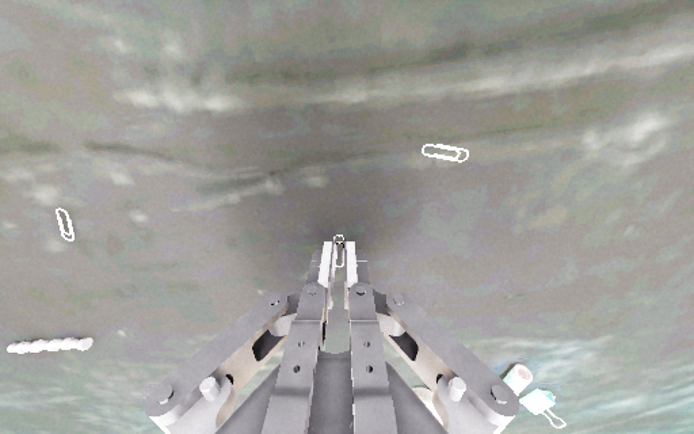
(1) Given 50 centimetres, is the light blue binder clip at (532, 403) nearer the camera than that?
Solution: Yes
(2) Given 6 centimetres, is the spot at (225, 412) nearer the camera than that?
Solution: No
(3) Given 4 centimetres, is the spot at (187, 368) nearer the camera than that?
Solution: No
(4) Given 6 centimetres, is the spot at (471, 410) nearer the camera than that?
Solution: No
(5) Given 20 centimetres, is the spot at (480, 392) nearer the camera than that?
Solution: Yes
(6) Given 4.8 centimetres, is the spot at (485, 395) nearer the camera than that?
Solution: No
